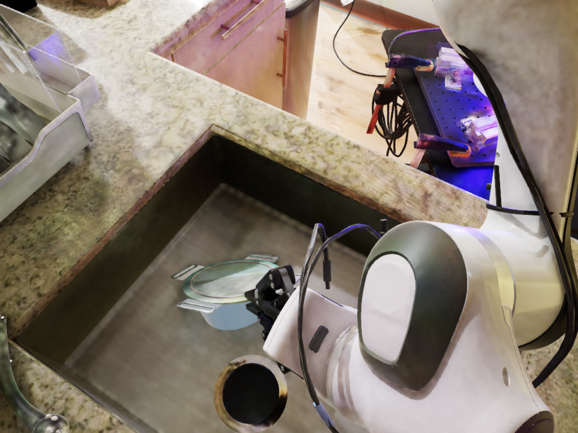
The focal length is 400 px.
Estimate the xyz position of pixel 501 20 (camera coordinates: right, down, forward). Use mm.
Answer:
(134, -124, 252)

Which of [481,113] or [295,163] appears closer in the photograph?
[295,163]

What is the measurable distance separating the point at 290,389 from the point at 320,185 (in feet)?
0.982

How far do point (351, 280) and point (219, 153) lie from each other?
31.1cm

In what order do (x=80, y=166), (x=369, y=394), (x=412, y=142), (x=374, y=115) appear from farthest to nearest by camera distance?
(x=412, y=142) → (x=374, y=115) → (x=80, y=166) → (x=369, y=394)

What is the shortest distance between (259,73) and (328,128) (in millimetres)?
696

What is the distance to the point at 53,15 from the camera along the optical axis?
0.771 meters

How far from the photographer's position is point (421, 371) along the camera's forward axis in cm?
25.0

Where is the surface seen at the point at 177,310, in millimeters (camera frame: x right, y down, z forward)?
(-175, 147, 627)

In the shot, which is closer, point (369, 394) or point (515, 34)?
point (515, 34)

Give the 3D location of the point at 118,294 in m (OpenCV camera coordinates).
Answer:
(-0.262, 0.121, 0.616)

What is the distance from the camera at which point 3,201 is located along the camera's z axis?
0.486 meters

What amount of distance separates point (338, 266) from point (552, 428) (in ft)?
1.449

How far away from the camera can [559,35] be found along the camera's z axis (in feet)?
0.821

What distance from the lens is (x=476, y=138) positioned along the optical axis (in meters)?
0.754

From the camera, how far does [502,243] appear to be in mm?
288

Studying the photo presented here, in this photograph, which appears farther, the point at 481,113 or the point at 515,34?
the point at 481,113

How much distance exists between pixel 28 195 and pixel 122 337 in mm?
240

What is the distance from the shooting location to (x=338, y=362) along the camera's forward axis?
32.1 cm

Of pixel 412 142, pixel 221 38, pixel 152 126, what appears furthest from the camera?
pixel 412 142

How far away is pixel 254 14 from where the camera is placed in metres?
1.023

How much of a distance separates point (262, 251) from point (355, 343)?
383mm

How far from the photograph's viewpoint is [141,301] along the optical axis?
24.82 inches
